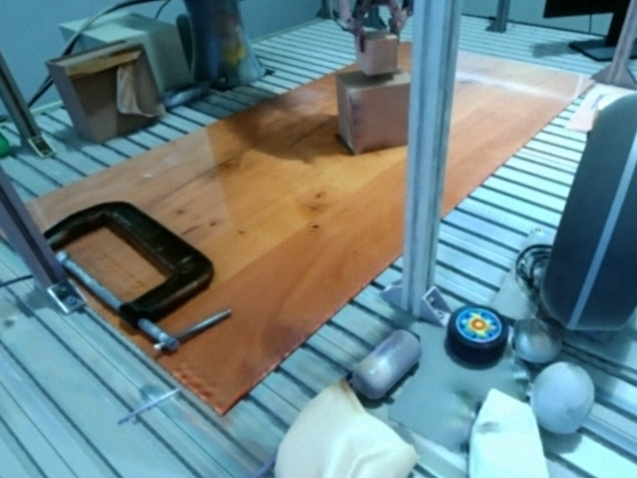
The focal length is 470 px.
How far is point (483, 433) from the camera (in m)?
0.436
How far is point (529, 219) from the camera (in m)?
0.761
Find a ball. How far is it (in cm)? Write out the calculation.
Location: (556, 409)
Endpoints: (562, 362), (562, 433)
Apparent size = 433 - 362 = 71 px
Actual size ≈ 6.7 cm
Distance from the camera = focal length * actual size / apparent size = 470 * 6.7 / 71 = 44.4 cm
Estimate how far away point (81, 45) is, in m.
1.089
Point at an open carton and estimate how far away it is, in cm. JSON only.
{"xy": [111, 83], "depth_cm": 95.6}
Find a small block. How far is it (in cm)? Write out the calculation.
Location: (384, 43)
Endpoints: (376, 30), (376, 74)
Apparent size = 74 - 30 = 44 px
Actual size ≈ 7.9 cm
Distance from the camera = focal length * actual size / apparent size = 470 * 7.9 / 44 = 84.4 cm
